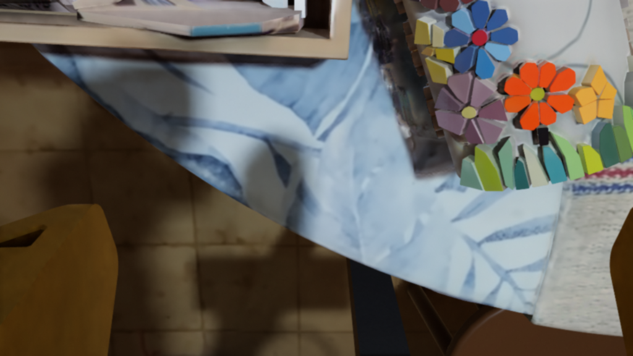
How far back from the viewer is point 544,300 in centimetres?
42.8

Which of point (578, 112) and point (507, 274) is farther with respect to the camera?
point (507, 274)

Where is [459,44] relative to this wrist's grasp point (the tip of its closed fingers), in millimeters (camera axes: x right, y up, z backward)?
(59, 69, -194)

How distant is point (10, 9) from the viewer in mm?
372

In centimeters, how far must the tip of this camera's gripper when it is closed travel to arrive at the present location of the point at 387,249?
33.5

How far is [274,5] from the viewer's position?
1.131 ft

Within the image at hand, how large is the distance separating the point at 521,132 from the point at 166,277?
1116 mm

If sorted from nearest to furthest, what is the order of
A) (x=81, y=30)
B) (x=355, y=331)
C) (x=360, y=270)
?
(x=81, y=30) < (x=355, y=331) < (x=360, y=270)

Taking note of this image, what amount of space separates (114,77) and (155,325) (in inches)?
41.17

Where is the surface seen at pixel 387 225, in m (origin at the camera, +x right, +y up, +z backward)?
(0.048, -0.032, -0.415)

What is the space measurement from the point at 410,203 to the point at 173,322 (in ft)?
3.409

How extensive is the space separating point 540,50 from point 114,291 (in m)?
0.237

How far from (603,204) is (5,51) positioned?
112.2 cm

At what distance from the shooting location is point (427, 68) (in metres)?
0.321

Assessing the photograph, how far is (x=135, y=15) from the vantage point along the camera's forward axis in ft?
1.011

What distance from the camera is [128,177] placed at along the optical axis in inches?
48.71

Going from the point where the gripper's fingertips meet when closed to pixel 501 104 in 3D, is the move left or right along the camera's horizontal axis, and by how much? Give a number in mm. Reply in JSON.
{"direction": "right", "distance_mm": 79}

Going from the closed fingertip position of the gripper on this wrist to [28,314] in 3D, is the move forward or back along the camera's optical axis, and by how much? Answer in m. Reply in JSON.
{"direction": "back", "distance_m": 0.027}

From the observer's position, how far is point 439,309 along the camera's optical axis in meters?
1.317

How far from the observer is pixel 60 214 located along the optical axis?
8.3 centimetres

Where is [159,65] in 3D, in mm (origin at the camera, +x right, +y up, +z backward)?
(-99, 71, -385)

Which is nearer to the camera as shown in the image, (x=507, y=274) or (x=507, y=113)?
(x=507, y=113)

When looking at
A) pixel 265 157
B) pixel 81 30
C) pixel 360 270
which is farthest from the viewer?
pixel 360 270

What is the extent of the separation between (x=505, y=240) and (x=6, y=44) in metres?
1.077

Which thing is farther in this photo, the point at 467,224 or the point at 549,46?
the point at 467,224

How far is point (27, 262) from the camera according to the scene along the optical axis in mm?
71

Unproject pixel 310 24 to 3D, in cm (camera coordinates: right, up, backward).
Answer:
(-0.4, 9.3, -37.2)
